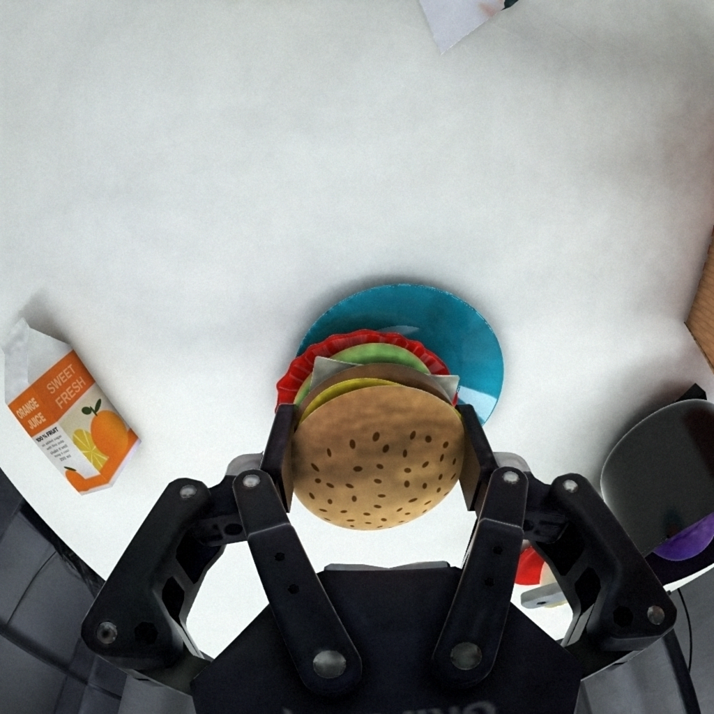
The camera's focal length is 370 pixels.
<question>How far is the toy juice carton @ (91, 450) from me, looking through this camera? Roughly is fine.</question>
<answer>16 cm.</answer>
<question>camera to the point at (589, 422) distance pls
Roughly is fine.</question>
<answer>19 cm.</answer>
<question>Depth comparison between the point at (263, 188) and the toy burger @ (355, 406): which is farther?</question>
<answer>The point at (263, 188).</answer>
